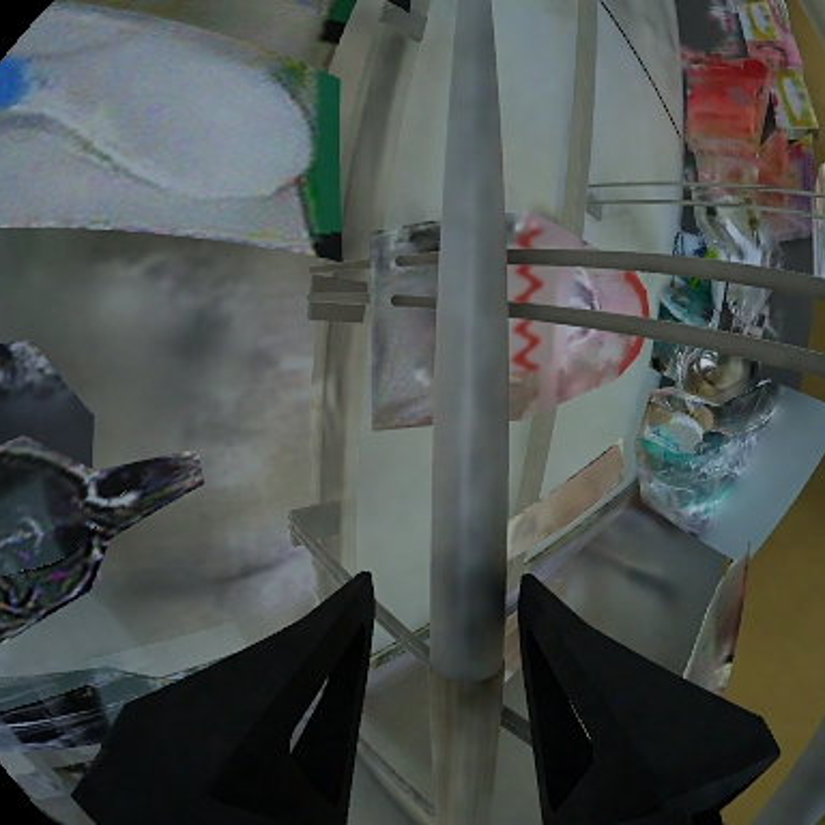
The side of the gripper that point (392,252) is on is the left.
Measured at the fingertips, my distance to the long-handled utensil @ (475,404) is 5.3 cm.
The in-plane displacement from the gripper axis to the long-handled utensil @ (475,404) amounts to 0.8 cm to the right and 5.2 cm up.
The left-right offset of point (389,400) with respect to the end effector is 2.3 cm to the left.
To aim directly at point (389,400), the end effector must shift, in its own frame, up.
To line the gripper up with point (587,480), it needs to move 9.0 cm to the right.
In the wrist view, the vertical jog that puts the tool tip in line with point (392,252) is 9.2 cm up.
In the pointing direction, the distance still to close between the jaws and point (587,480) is 14.5 cm.
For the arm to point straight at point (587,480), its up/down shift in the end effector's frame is 4.4 cm down.
